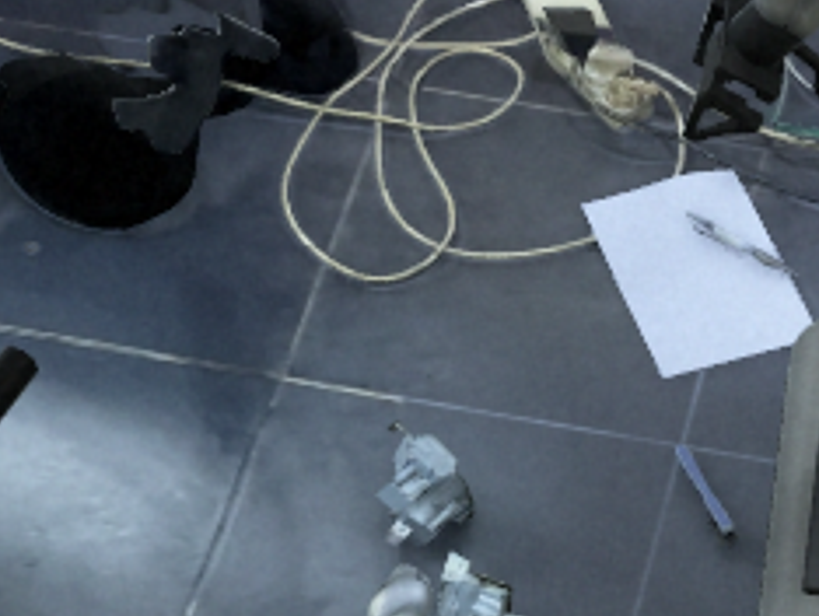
1. Tell me how wide the white paper sheet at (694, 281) is.
A. 0.30 m
B. 0.17 m
C. 0.09 m
D. 0.54 m
B. 0.17 m
2. In the actual world, the white paper sheet at (694, 281) is how far from the grey mechanical component at (428, 484)?
A. 0.88 m
B. 4.25 m
C. 0.40 m
D. 1.94 m
C. 0.40 m
3. Range to the white paper sheet?
A. 6.86 m
B. 3.85 m
B. 3.85 m
